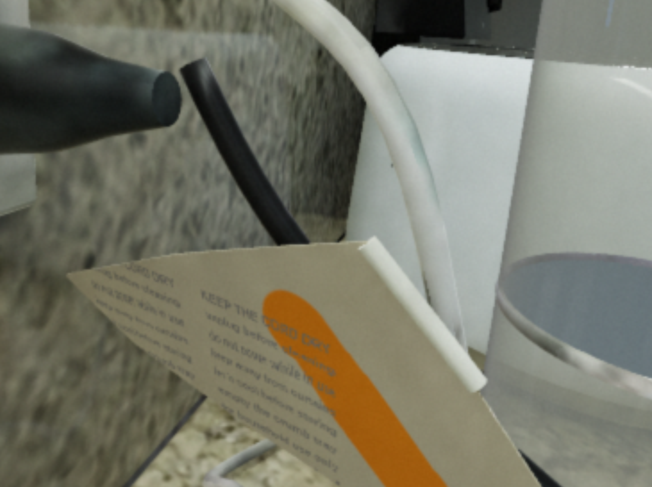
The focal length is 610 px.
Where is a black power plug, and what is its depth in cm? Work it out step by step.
Pixel: (66, 91)
Opposite edges: (22, 153), (46, 32)
Apparent span = √((46 − 22)² + (153 − 32)²) = 123 px
Physical span ≈ 2.7 cm
Depth = focal length × physical span ÷ apparent span = 610 × 2.7 ÷ 123 = 13.4 cm
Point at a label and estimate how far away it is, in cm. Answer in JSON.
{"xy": [227, 320], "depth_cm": 15.4}
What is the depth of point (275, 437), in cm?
16.5
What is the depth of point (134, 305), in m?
0.179
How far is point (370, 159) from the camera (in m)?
0.437
